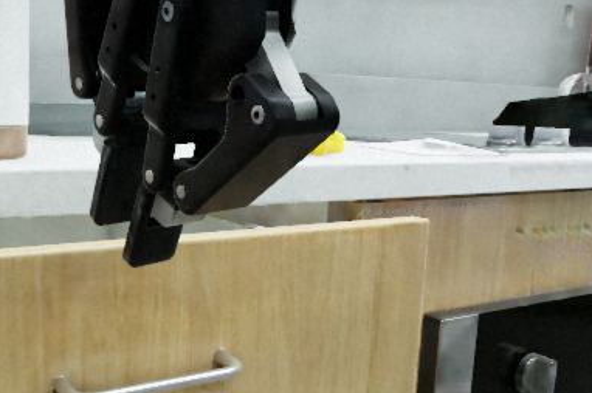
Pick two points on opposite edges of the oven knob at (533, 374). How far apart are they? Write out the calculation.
Actual span ≈ 3.6 cm
Edge pixels: (516, 369), (554, 381)
Span in pixels = √((554 - 516)² + (381 - 369)²) = 40 px
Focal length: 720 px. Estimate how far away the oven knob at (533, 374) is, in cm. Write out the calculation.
Distance = focal length × actual span / span in pixels = 720 × 3.6 / 40 = 64.8 cm
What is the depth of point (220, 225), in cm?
69.7
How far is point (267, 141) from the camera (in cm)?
20.2
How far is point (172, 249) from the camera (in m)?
0.288
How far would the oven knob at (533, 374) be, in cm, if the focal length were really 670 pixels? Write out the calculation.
Distance = focal length × actual span / span in pixels = 670 × 3.6 / 40 = 60.3 cm
